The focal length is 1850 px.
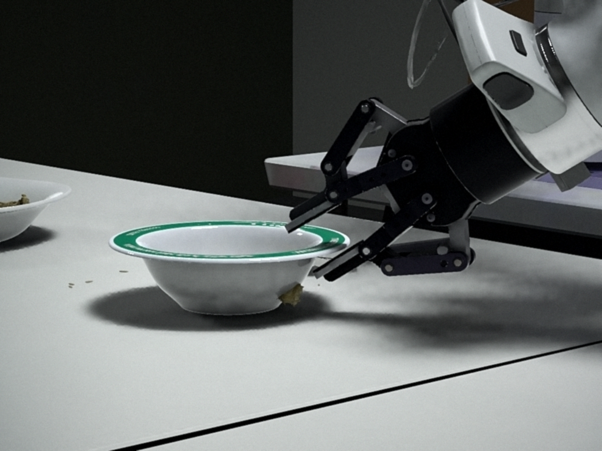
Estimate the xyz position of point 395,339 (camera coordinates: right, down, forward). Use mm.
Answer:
(61, 73, 1187)

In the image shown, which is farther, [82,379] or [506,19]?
[506,19]

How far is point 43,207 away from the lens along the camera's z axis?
5.094ft

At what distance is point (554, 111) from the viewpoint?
1.152 metres

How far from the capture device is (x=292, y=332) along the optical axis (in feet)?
3.962

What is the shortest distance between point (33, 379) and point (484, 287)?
1.332ft

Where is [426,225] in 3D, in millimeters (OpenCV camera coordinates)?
(84, 0, 1231)

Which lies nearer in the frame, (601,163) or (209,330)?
(209,330)

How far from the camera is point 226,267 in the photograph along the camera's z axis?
1227 mm

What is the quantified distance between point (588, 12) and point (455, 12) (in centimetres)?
8.3

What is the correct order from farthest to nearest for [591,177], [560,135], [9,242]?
1. [591,177]
2. [9,242]
3. [560,135]

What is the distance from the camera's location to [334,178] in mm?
1247

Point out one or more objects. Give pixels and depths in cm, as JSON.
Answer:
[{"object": "green-rimmed white bowl", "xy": [223, 267], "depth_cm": 122.7}]

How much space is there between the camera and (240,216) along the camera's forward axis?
1699 millimetres

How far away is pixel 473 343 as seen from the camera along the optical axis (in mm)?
1177

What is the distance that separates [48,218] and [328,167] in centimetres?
51.4

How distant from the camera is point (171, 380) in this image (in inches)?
42.50

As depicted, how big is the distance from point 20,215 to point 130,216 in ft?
0.626
